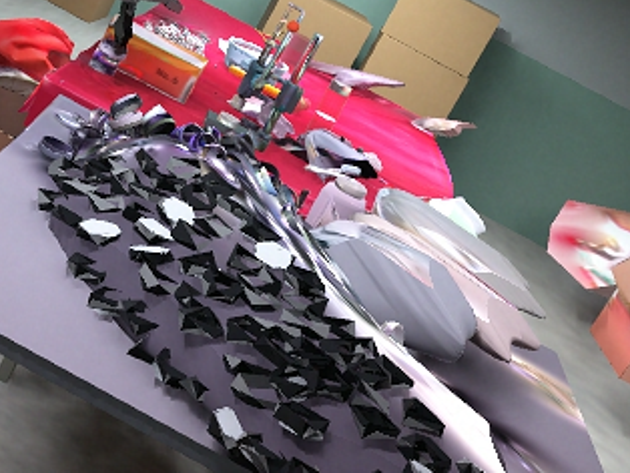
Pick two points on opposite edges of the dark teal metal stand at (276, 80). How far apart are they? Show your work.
True size ~ 16.2 cm
Opposite edges: (250, 65), (302, 95)
Size in the image = sqrt((302 - 250)**2 + (95 - 65)**2) = 60 px
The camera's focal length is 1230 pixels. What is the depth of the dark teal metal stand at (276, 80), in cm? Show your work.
Distance from the camera = focal length * true size / size in the image = 1230 * 16.2 / 60 = 332.1 cm
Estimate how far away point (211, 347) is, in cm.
180.5
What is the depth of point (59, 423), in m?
2.95
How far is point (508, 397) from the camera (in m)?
2.49
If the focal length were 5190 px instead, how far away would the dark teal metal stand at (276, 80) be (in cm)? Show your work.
Distance from the camera = focal length * true size / size in the image = 5190 * 16.2 / 60 = 1401.3 cm
